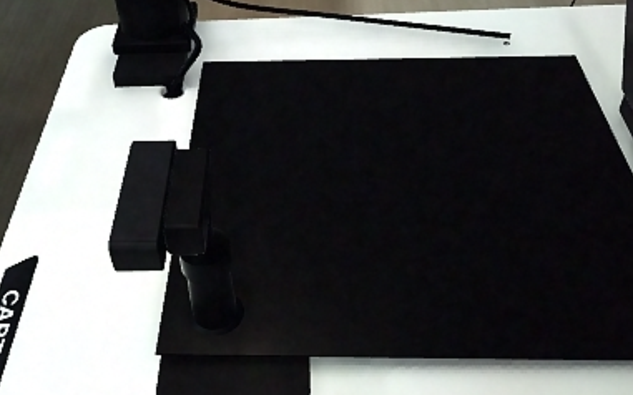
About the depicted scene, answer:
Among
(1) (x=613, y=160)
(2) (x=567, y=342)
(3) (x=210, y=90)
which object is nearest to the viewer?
(2) (x=567, y=342)

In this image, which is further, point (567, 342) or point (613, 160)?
point (613, 160)

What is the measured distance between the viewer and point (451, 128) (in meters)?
0.55

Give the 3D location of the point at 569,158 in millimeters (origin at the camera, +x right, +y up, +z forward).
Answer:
(174, 27, 525)

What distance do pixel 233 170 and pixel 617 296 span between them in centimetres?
25.5

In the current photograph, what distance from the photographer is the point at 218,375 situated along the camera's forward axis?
39.9cm

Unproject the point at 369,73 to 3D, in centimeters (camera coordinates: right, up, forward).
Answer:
(4.2, 10.0, 59.8)

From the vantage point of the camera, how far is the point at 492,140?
1.767 ft

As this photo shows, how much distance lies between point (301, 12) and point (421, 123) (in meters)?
0.17

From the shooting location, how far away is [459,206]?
19.25 inches

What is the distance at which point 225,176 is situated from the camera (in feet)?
1.66

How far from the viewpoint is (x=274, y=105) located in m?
0.57

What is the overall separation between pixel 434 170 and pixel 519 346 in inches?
5.81

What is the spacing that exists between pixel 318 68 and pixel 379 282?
0.23 metres

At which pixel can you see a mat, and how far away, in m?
(348, 173), 0.511 m

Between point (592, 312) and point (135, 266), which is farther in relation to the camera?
point (592, 312)

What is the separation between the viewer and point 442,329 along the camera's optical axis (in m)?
0.42

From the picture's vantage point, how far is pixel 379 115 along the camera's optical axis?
0.56 meters
